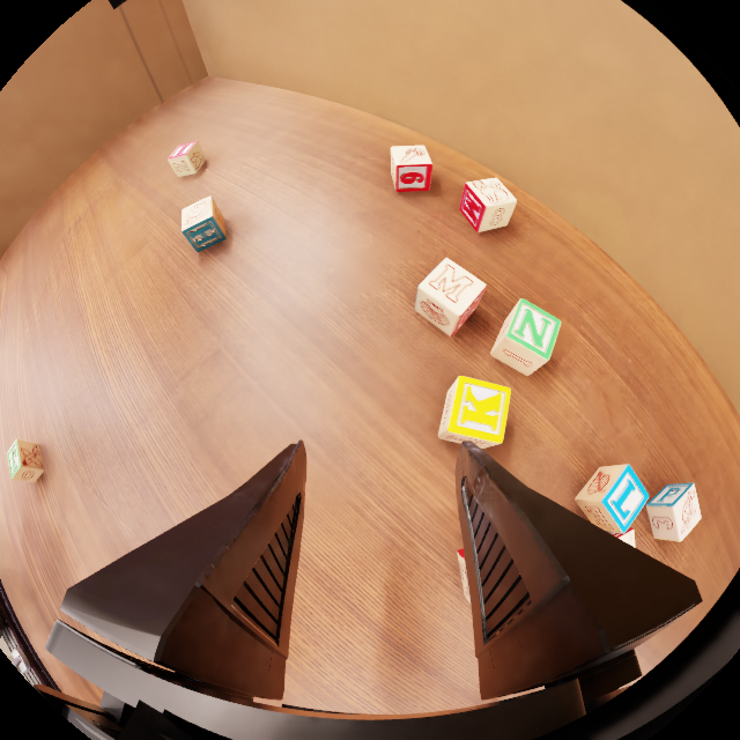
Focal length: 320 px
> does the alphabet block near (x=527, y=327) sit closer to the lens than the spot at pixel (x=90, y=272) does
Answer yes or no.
yes
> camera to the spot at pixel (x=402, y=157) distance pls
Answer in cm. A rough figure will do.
about 21 cm
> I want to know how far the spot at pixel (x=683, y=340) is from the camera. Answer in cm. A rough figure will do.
about 19 cm
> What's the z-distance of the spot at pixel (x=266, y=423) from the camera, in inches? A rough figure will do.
about 7 in
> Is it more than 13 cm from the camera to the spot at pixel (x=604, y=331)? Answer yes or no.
yes
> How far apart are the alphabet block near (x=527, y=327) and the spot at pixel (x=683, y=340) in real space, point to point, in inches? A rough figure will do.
about 8 in
